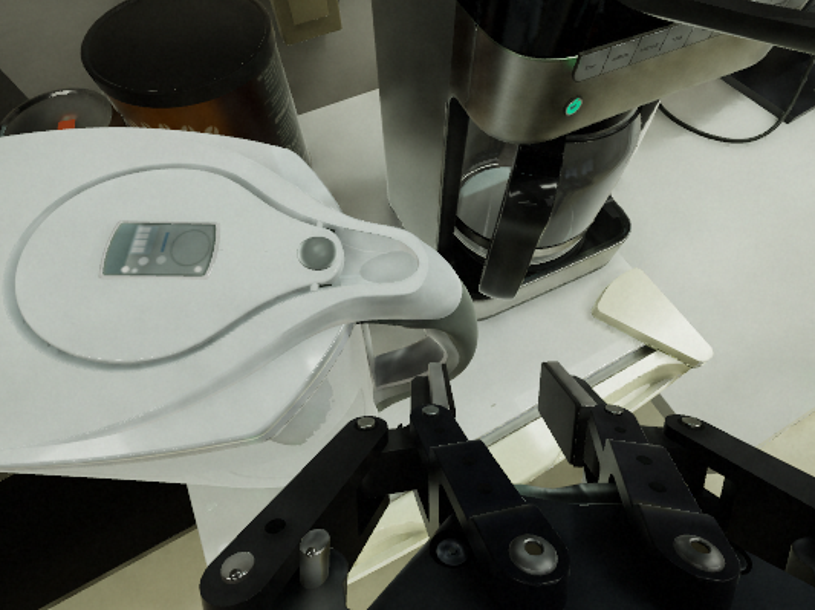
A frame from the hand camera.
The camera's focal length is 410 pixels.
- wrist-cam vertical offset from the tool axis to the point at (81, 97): 15.8 cm up
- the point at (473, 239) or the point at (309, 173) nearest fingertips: the point at (309, 173)
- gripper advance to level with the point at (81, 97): 24.3 cm
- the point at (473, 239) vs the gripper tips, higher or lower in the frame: higher
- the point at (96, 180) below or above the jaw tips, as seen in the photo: above
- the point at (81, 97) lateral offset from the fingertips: 32.4 cm left
